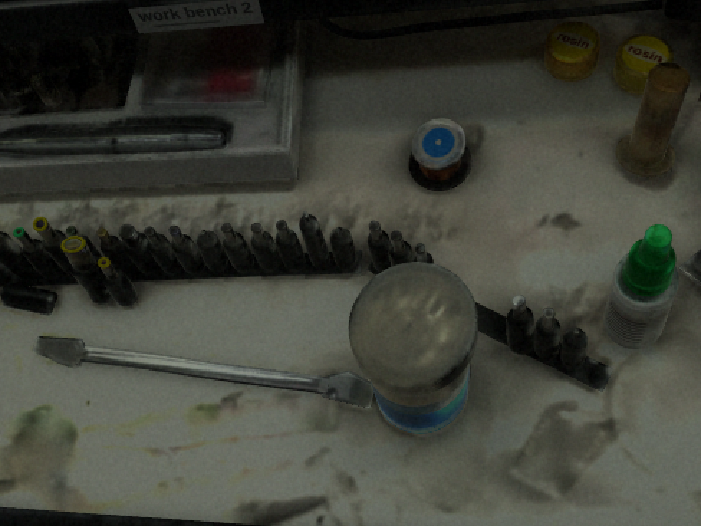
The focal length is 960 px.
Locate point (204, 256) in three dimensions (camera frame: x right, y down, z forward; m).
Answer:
(-0.073, -0.003, 0.479)

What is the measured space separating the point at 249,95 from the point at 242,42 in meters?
0.037

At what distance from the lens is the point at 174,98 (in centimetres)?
51.3

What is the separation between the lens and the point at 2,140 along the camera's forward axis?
0.513 m

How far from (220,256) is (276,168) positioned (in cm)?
6.0

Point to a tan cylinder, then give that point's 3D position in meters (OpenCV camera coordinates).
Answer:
(664, 95), at (0.141, -0.075, 0.434)

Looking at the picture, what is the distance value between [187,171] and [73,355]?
0.114 meters

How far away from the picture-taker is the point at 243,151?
1.637 feet

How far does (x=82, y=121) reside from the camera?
523 millimetres

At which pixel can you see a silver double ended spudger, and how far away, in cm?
[359, 388], 45.5 cm

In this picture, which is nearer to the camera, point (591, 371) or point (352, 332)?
point (352, 332)

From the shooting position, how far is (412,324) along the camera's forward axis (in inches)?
15.18

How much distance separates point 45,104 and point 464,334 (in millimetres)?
283

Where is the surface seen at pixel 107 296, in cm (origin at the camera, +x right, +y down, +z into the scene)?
(-12.6, 1.7, 49.3)

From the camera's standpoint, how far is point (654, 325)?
1.403ft

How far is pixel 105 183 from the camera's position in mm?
526

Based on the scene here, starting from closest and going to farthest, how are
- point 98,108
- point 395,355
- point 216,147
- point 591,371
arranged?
1. point 395,355
2. point 591,371
3. point 216,147
4. point 98,108

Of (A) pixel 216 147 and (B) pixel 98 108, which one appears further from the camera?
(B) pixel 98 108

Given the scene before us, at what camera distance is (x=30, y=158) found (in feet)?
1.684
